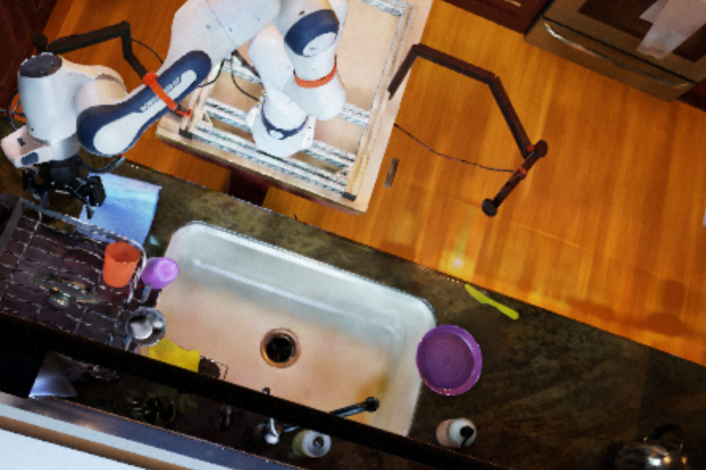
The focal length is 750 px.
Width of the purple plate @ (x=452, y=362) please. In m, please. A rough figure will do. Just the number.
Answer:
0.2
camera to the purple plate @ (x=452, y=362) distance pls
In m, please. A rough figure will do. Just the number.
Answer:
2.0
Please tell me the depth of the potted plant @ (x=157, y=410) as seen from the camera. In m, please. A rough figure will do. Just the number.
Answer:
1.7
